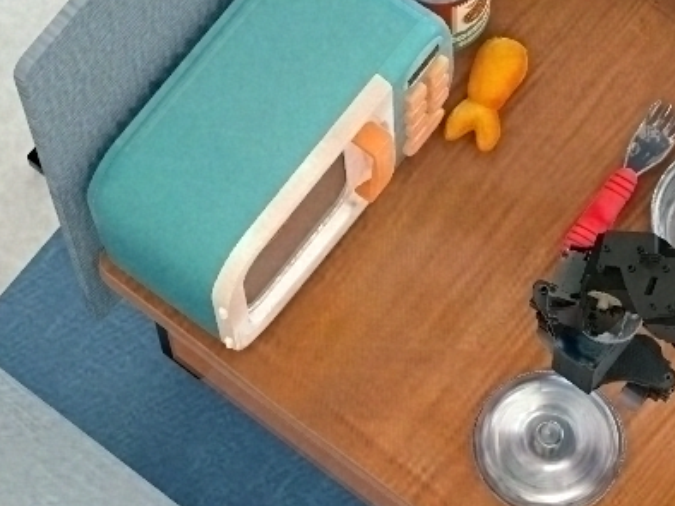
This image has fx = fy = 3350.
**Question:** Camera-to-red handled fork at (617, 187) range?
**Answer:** 2.12 m

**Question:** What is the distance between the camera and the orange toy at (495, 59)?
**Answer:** 2.14 m

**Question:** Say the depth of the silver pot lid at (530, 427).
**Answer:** 2.07 m

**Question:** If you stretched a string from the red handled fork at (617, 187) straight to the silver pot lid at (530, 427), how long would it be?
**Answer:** 0.17 m

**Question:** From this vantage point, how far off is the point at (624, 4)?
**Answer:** 2.18 m

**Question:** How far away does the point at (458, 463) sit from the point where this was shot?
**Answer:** 2.08 m

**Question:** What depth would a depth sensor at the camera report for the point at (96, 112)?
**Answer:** 1.97 m

